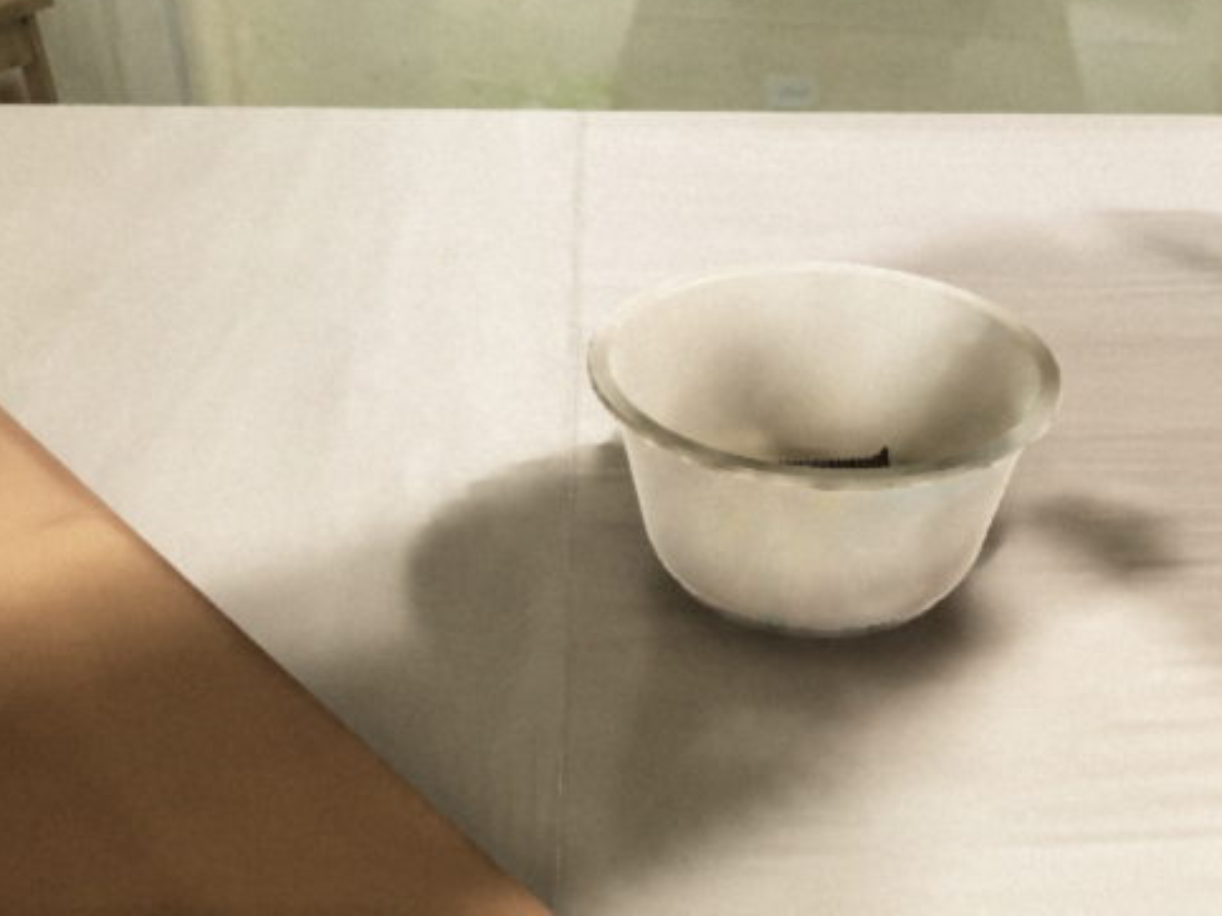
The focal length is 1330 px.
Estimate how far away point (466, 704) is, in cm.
23.3
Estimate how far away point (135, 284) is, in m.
0.38
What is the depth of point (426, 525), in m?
0.28
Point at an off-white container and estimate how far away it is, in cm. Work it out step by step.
Location: (740, 517)
Endpoints: (627, 449), (1024, 449)
Apparent span = 1024 - 627 = 397 px
True span ≈ 7.1 cm
Distance from the camera = focal length * true span / apparent span = 1330 * 7.1 / 397 = 23.8 cm
